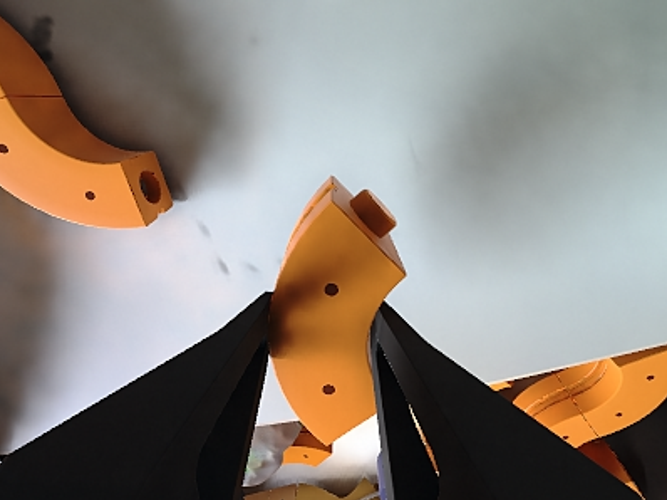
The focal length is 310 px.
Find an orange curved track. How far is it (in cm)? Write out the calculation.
Pixel: (339, 286)
Edge pixels: (271, 298), (372, 320)
Size in pixels = √((372 − 271)² + (320 − 298)²) = 103 px
Actual size ≈ 3.2 cm
Distance = focal length × actual size / size in pixels = 310 × 3.2 / 103 = 9.6 cm
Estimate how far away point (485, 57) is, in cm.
15.9
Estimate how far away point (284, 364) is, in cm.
10.7
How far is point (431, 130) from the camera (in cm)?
16.3
